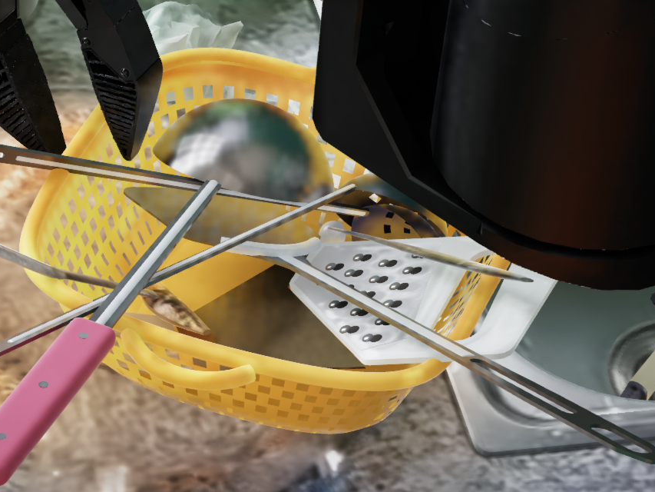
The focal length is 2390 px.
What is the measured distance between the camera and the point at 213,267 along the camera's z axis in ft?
4.18

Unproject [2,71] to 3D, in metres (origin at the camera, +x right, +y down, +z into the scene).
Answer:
(-0.165, -0.088, 1.213)

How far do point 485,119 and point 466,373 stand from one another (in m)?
0.59

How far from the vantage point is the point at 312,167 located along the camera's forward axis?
1.22 metres

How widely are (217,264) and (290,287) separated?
0.231ft

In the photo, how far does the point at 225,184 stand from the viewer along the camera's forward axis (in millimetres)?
1201

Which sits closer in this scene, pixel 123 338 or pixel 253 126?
pixel 123 338

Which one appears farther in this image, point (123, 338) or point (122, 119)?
point (122, 119)

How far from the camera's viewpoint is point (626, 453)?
1.00 m

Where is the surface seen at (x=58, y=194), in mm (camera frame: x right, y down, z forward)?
(-134, -26, 1195)

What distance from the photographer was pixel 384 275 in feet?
3.92

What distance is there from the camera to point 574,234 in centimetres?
66.0

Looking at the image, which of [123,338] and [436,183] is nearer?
[436,183]

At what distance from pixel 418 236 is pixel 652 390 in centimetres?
25.5

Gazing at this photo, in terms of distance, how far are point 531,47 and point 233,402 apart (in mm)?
596

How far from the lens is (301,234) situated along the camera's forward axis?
1252 millimetres

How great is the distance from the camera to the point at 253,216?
1.26m
